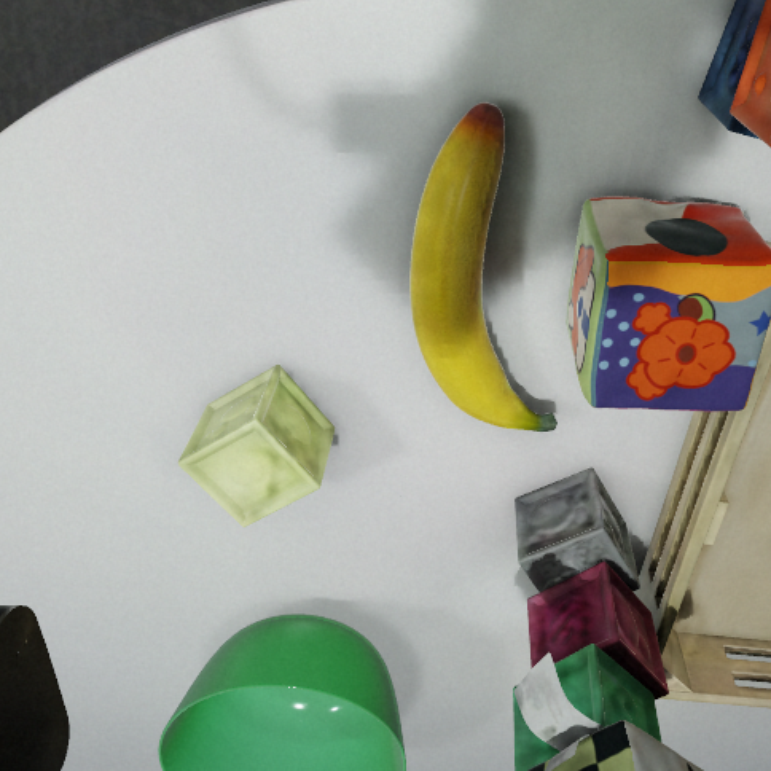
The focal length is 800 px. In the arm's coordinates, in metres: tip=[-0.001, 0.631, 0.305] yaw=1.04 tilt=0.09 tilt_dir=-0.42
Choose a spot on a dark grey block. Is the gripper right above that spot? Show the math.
Dark grey block: at (587, 534)
Where the gripper would land: (473, 55)
Offset right in the image ≈ 0.061 m
Offset up in the image ≈ -0.247 m
Image right, in the arm's axes = (cos(yaw), sin(yaw)) = (cos(1.04), sin(1.04)) = (0.506, 0.862)
Image up, in the arm's axes = (-sin(yaw), cos(yaw)) = (-0.862, 0.506)
Move = offset right · image right + offset up · image up = 0.061 · (0.506, 0.862) + (-0.247) · (-0.862, 0.506) = (0.244, -0.072) m
New position = tip + move = (-0.001, 0.631) + (0.244, -0.072) = (0.243, 0.559) m
Length of the move = √(0.244² + (-0.072)²) = 0.254 m
Lined up (within 0.02 m)? 0.254 ≥ 0.02, so no
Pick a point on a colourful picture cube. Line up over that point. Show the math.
Colourful picture cube: at (636, 287)
Where the gripper would land: (473, 55)
Offset right in the image ≈ 0.070 m
Offset up in the image ≈ -0.081 m
Image right, in the arm's axes = (cos(yaw), sin(yaw)) = (cos(1.04), sin(1.04)) = (0.506, 0.862)
Image up, in the arm's axes = (-sin(yaw), cos(yaw)) = (-0.862, 0.506)
Move = offset right · image right + offset up · image up = 0.070 · (0.506, 0.862) + (-0.081) · (-0.862, 0.506) = (0.105, 0.019) m
New position = tip + move = (-0.001, 0.631) + (0.105, 0.019) = (0.104, 0.650) m
Length of the move = √(0.105² + 0.019²) = 0.107 m
Lined up to begin with (within 0.02 m)? 0.107 ≥ 0.02, so no
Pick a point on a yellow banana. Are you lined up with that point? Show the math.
Yellow banana: at (454, 360)
Where the gripper would land: (473, 55)
Offset right in the image ≈ -0.010 m
Offset up in the image ≈ -0.143 m
Image right, in the arm's axes = (cos(yaw), sin(yaw)) = (cos(1.04), sin(1.04)) = (0.506, 0.862)
Image up, in the arm's axes = (-sin(yaw), cos(yaw)) = (-0.862, 0.506)
Move = offset right · image right + offset up · image up = -0.010 · (0.506, 0.862) + (-0.143) · (-0.862, 0.506) = (0.118, -0.081) m
New position = tip + move = (-0.001, 0.631) + (0.118, -0.081) = (0.117, 0.550) m
Length of the move = √(0.118² + (-0.081)²) = 0.143 m
Lined up (within 0.02 m)? 0.143 ≥ 0.02, so no
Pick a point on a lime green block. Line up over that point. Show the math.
Lime green block: at (231, 457)
Where the gripper would land: (473, 55)
Offset right in the image ≈ -0.128 m
Offset up in the image ≈ -0.193 m
Image right, in the arm's axes = (cos(yaw), sin(yaw)) = (cos(1.04), sin(1.04)) = (0.506, 0.862)
Image up, in the arm's axes = (-sin(yaw), cos(yaw)) = (-0.862, 0.506)
Move = offset right · image right + offset up · image up = -0.128 · (0.506, 0.862) + (-0.193) · (-0.862, 0.506) = (0.102, -0.208) m
New position = tip + move = (-0.001, 0.631) + (0.102, -0.208) = (0.101, 0.423) m
Length of the move = √(0.102² + (-0.208)²) = 0.232 m
Lined up to begin with (within 0.02 m)? 0.232 ≥ 0.02, so no
